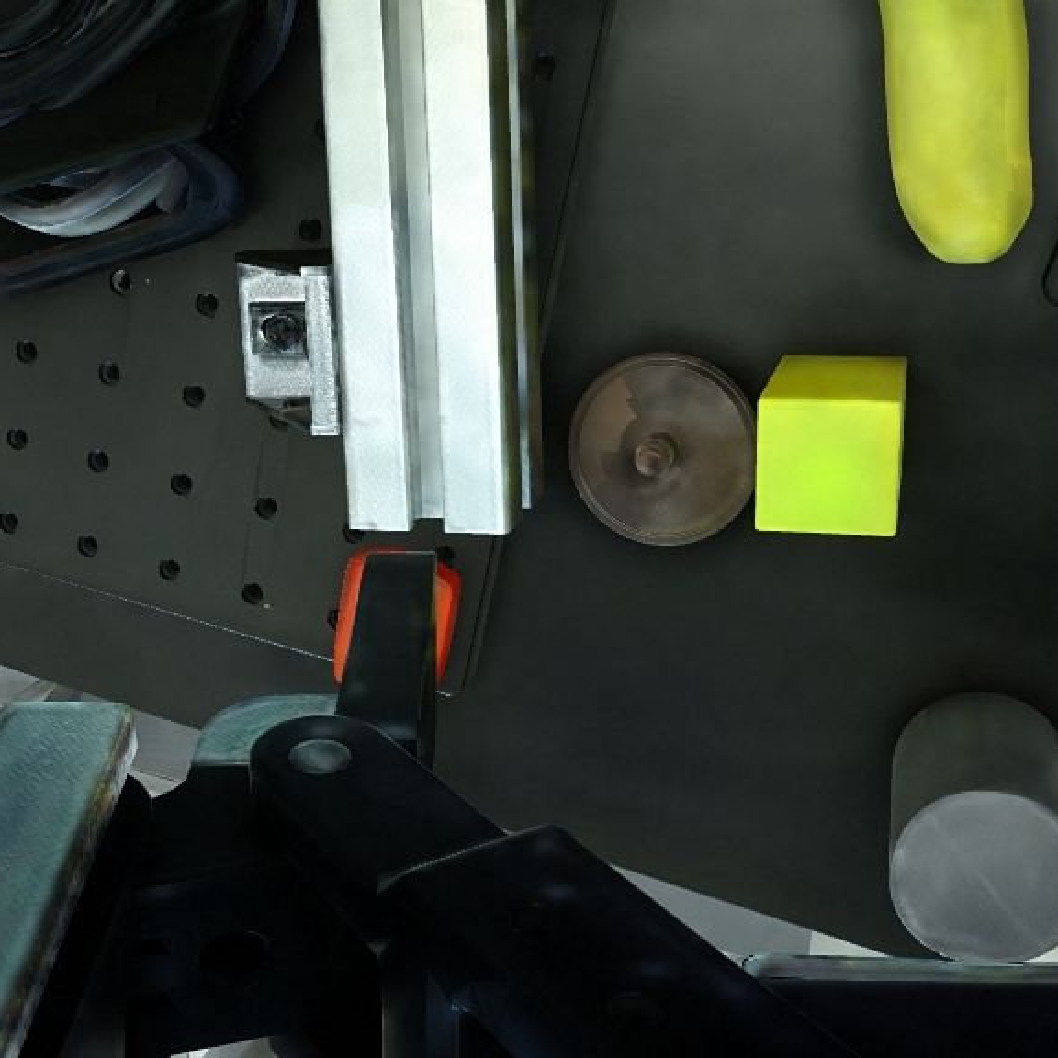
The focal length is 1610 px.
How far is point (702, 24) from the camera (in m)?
0.385
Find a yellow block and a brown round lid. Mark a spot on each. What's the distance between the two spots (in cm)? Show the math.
Yellow block: at (851, 419), depth ≈ 33.9 cm
Brown round lid: at (689, 427), depth ≈ 40.0 cm
Gap in the image plane ≈ 2.4 cm
Depth gap = 40.0 - 33.9 = 6.1 cm
Total distance = √(gap in the image plane² + depth gap²) = √(2.4² + 6.1²) = 6.6 cm
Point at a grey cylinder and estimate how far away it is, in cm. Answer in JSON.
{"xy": [983, 891], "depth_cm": 35.8}
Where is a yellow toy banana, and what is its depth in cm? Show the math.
Pixel: (974, 118)
Edges: (889, 134), (1028, 124)
Span in the image = √((1028 - 889)² + (134 - 124)²) = 139 px
Real span ≈ 2.9 cm
Distance from the camera = focal length · real span / span in the image = 1610 · 2.9 / 139 = 33.6 cm
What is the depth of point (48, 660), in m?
0.484
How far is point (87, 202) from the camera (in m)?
0.396
